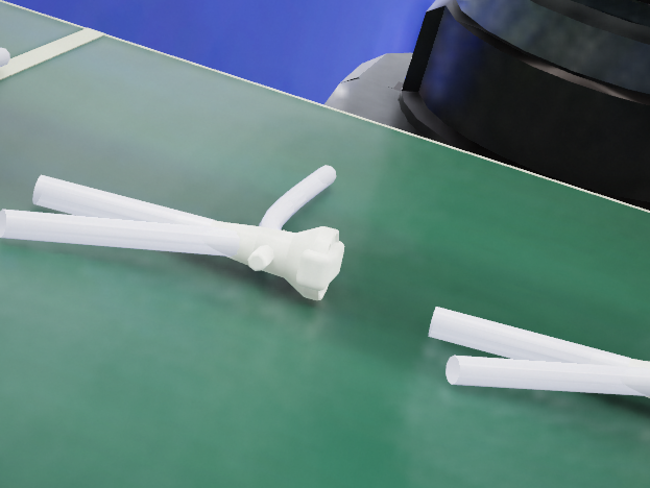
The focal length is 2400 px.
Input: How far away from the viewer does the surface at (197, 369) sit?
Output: Maybe 33.5 cm.
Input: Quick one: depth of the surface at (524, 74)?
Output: Looks like 58.7 cm.
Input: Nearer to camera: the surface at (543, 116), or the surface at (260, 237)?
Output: The surface at (260, 237) is closer.
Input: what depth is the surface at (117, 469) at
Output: Its depth is about 29.1 cm.
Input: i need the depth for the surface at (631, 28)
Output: Roughly 58.8 cm.
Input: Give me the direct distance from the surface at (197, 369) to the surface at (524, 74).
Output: Around 26.7 cm.
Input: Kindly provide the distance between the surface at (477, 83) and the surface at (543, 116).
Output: Close to 2.0 cm.
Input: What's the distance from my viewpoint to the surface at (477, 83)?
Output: Somewhere near 59.7 cm.
